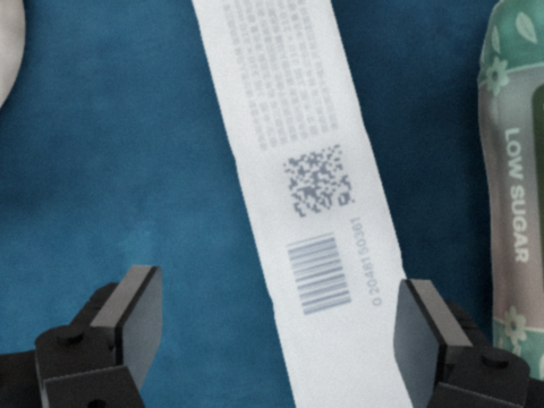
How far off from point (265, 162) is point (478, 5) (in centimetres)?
14.7

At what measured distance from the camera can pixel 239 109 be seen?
20.9 cm

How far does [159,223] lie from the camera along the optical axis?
284mm

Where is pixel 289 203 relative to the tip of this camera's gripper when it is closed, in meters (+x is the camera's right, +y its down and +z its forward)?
(0.004, -0.027, 0.055)

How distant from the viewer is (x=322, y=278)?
207mm

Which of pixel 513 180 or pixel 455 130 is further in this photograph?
pixel 455 130

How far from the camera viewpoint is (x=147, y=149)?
28.5cm

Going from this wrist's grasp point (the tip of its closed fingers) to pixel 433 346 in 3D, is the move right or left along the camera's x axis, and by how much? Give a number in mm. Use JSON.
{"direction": "right", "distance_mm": 30}

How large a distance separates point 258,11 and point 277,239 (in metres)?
0.08

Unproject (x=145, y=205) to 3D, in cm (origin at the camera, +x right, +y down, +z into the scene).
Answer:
(-6.1, 0.1, 28.4)

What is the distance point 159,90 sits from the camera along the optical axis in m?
0.29

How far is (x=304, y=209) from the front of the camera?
8.18 inches

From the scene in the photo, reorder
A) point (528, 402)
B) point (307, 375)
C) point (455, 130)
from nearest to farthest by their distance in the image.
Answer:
point (528, 402) < point (307, 375) < point (455, 130)

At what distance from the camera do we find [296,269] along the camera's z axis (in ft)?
0.68

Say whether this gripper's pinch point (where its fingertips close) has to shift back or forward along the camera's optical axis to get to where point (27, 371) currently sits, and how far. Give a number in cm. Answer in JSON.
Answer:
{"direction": "back", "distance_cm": 4.6}

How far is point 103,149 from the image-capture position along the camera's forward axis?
0.29m

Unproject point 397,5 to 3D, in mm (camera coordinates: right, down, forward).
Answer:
(59, -94, 283)

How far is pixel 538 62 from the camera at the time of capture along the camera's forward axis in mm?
226

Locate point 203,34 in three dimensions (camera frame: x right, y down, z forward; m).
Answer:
(-0.025, -0.061, 0.212)

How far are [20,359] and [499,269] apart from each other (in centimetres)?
20.0

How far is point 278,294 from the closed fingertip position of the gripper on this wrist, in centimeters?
5.5

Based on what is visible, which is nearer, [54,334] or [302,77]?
[54,334]

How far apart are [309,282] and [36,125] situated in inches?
6.48

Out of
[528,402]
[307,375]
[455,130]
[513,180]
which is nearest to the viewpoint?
[528,402]

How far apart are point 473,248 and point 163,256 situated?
14.5 centimetres
